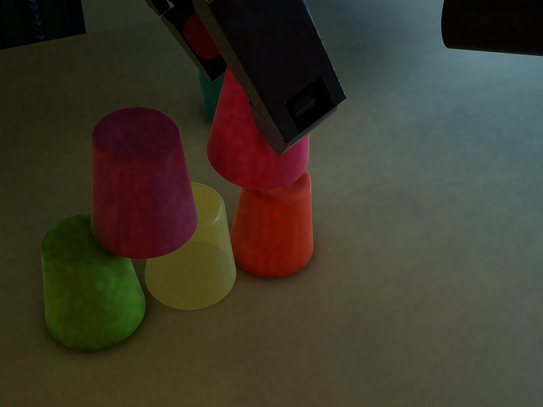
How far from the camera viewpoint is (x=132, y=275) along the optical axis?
1.545 ft

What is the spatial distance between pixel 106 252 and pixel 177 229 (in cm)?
5.2

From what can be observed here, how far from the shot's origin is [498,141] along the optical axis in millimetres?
693

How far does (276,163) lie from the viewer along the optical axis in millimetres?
426

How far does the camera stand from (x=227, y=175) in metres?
0.439

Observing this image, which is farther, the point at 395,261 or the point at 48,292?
the point at 395,261

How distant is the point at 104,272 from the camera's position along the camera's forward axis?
1.425 feet

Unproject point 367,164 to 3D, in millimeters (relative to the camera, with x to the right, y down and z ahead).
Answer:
(100, -41, 649)

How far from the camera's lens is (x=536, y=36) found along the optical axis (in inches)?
8.02

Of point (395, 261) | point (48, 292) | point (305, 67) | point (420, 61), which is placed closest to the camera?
point (305, 67)

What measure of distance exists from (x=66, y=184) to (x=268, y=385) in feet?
0.922

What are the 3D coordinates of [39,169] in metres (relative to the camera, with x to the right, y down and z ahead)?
(-0.224, -0.033, 0.610)

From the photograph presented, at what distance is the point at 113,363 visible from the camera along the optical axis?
0.468m

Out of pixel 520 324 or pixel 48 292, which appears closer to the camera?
pixel 48 292

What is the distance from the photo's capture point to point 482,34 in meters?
0.214

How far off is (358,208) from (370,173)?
0.056m

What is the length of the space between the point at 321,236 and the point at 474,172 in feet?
0.644

